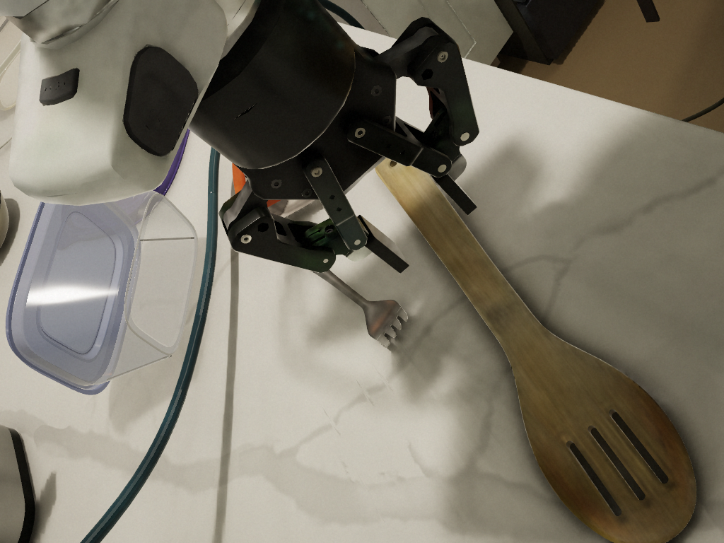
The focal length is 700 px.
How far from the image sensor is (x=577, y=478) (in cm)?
32.1

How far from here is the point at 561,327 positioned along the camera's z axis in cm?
36.3

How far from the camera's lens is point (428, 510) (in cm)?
36.2

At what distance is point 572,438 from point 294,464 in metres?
0.173

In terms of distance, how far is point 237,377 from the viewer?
48.4 centimetres

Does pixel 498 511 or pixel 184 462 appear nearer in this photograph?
pixel 498 511

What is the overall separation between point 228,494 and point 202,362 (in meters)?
0.106

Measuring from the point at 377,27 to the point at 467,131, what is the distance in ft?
3.623

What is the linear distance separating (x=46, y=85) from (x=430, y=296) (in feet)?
0.826

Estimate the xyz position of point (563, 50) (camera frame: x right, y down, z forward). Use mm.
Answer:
(479, -524, 1663)

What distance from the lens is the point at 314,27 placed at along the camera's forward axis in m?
0.263

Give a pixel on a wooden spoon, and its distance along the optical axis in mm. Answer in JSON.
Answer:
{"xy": [556, 415], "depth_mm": 338}

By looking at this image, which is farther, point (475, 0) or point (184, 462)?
point (475, 0)

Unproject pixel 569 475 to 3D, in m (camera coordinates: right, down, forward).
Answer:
(0.096, 0.094, 0.323)

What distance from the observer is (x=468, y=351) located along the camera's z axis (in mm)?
389

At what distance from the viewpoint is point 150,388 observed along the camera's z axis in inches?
21.02

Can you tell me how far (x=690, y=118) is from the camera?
117.6cm

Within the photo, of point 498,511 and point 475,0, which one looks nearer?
point 498,511
